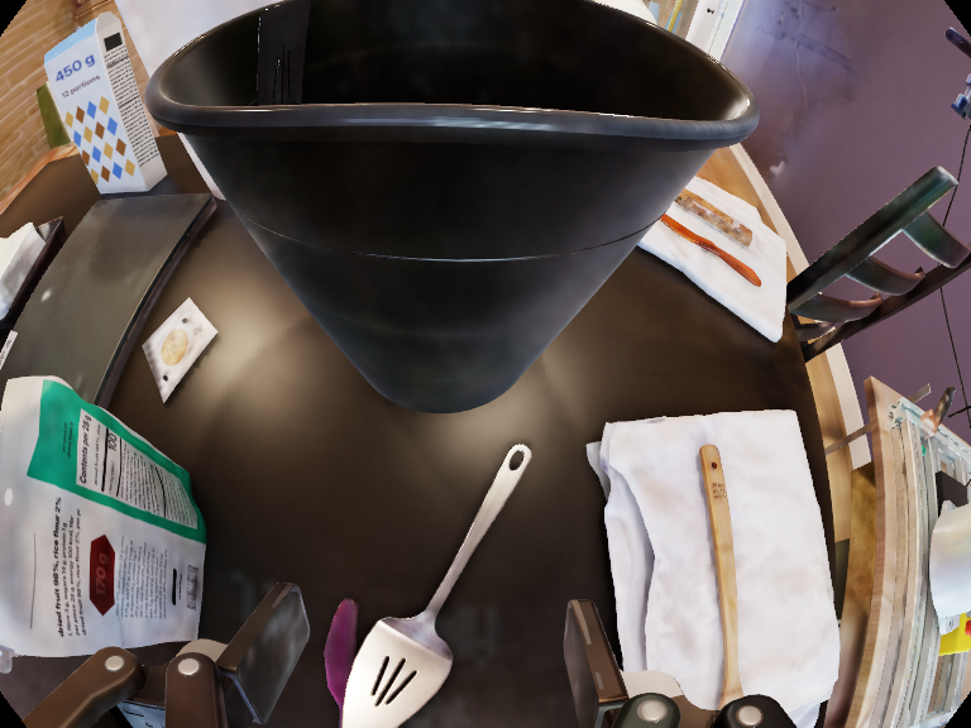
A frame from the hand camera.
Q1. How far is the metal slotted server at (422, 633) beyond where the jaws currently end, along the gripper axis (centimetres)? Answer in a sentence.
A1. Along the gripper's pointing direction, the metal slotted server at (422, 633) lies ahead of the fingertips by 12.6 centimetres.

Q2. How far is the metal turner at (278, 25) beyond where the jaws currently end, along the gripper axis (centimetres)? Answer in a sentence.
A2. Along the gripper's pointing direction, the metal turner at (278, 25) lies ahead of the fingertips by 5.4 centimetres.

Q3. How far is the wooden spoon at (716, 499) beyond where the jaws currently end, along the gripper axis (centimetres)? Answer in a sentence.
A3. Along the gripper's pointing direction, the wooden spoon at (716, 499) lies ahead of the fingertips by 17.5 centimetres.

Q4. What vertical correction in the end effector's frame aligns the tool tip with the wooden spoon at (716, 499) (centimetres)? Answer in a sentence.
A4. For the arm to point straight at the wooden spoon at (716, 499), its up/down shift in the gripper's frame is 5.4 centimetres down.

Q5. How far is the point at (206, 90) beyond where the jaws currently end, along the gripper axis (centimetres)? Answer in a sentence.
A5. Along the gripper's pointing direction, the point at (206, 90) lies ahead of the fingertips by 5.0 centimetres.

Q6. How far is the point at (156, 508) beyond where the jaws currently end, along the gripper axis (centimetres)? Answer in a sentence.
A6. Along the gripper's pointing direction, the point at (156, 508) lies ahead of the fingertips by 8.9 centimetres.

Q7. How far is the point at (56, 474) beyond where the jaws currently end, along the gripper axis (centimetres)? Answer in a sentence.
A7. Along the gripper's pointing direction, the point at (56, 474) lies ahead of the fingertips by 0.9 centimetres.

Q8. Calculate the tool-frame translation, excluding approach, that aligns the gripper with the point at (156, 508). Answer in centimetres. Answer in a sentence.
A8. In the tool frame, pointing the fingers straight at the point at (156, 508) calls for a shift of 20.4 centimetres left and 3.2 centimetres down.

